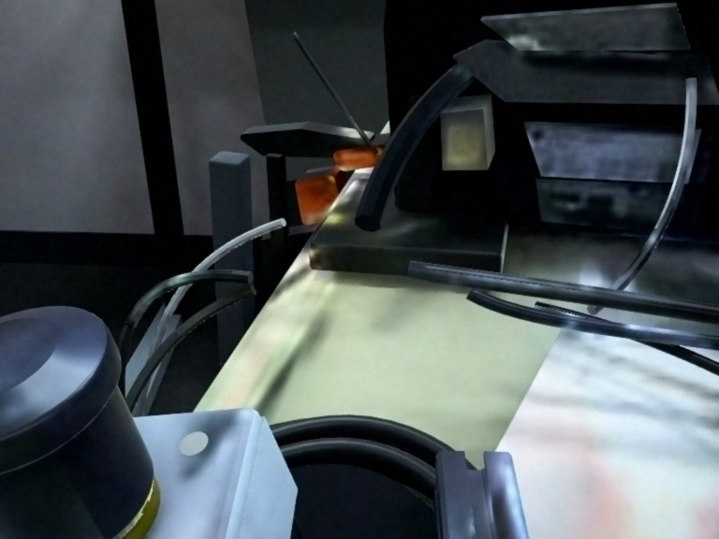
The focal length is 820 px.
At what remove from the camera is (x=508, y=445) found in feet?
1.03

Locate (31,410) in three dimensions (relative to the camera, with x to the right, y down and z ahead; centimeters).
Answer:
(-5.5, 2.4, 13.7)

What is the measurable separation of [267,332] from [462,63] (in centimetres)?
17.9

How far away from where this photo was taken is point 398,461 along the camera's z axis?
0.962 feet

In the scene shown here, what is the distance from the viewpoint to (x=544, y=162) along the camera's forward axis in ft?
1.51

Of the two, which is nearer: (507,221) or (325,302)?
(325,302)

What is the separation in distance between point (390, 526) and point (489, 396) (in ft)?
0.36

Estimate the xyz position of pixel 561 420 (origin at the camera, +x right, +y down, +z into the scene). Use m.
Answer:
(0.081, 0.061, 0.329)

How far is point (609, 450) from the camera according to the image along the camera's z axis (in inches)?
12.28

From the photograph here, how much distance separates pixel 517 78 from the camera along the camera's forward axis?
1.447 feet

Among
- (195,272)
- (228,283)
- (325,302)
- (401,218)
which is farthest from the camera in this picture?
(228,283)

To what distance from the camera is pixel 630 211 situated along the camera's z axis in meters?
0.47

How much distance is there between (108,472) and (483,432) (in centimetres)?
21.9

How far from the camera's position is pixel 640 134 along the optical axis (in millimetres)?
437

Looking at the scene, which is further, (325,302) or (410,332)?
(325,302)

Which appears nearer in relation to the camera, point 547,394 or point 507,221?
point 547,394

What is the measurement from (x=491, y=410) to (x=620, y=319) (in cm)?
11.0

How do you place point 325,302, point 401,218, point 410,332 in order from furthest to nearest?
point 401,218, point 325,302, point 410,332

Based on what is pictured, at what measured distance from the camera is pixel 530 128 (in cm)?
45.3

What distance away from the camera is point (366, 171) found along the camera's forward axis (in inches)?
25.02

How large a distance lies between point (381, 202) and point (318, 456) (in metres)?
0.14

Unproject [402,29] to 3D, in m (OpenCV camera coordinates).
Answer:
(0.023, -0.132, 0.451)

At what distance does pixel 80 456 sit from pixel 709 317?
0.23 metres
